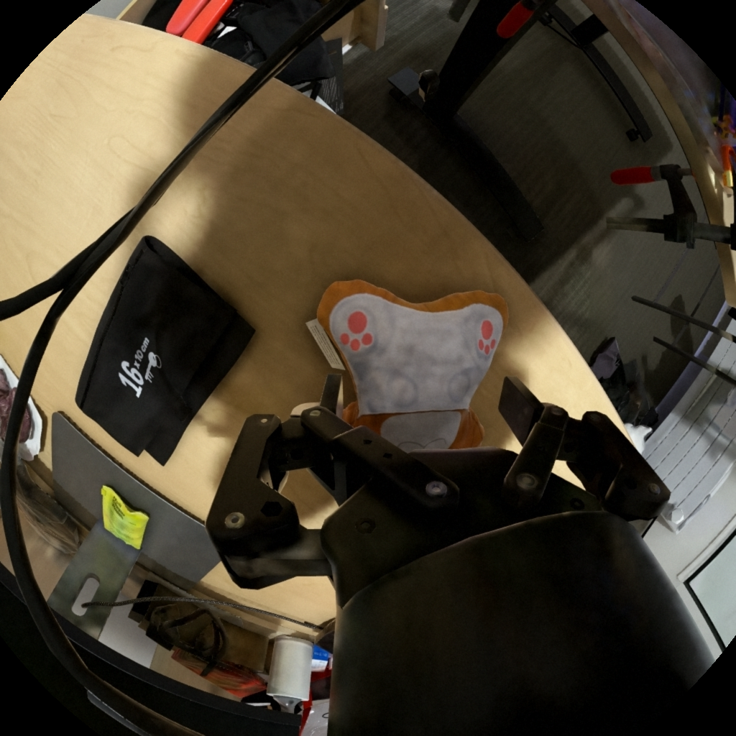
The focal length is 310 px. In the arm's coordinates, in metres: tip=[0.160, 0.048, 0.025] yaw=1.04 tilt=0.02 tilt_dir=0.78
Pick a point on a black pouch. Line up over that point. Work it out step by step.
Black pouch: at (172, 368)
Spot straight below the gripper: (412, 361)
Gap right in the picture: about -0.161 m
Gap up in the picture: about 0.001 m
Picture right, in the arm's axes = (cos(yaw), sin(yaw)) = (cos(1.04), sin(1.04)) = (0.506, 0.862)
Picture up, in the arm's axes = (-sin(yaw), cos(yaw)) = (-0.862, 0.506)
Move = gap right * picture right + gap up * picture up = -0.161 * (0.506, 0.862) + 0.001 * (-0.862, 0.506) = (-0.082, -0.138) m
Goal = tip + move = (0.160, 0.048) + (-0.082, -0.138) = (0.078, -0.090) m
Distance to move = sqrt((-0.082)^2 + (-0.138)^2) = 0.161 m
Lined up before the move (within 0.02 m)? 0.161 >= 0.02, so no
